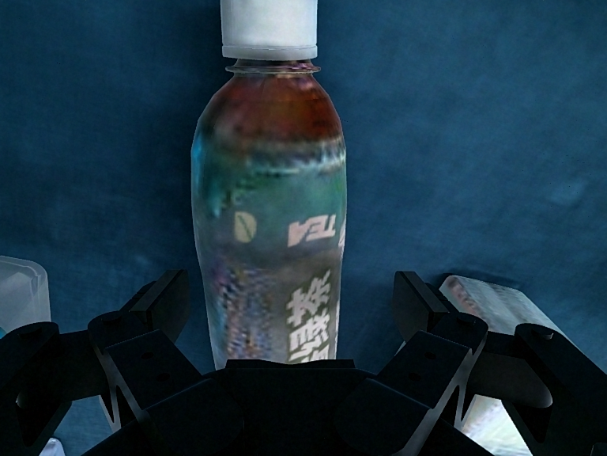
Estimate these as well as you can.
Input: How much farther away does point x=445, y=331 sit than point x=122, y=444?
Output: 3.5cm
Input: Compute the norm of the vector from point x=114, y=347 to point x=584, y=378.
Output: 10.5cm
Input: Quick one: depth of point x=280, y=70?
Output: 10.3cm
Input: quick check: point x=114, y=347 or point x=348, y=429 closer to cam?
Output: point x=348, y=429
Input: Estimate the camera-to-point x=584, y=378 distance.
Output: 7.8cm
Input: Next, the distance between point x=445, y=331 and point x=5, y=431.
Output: 10.5cm
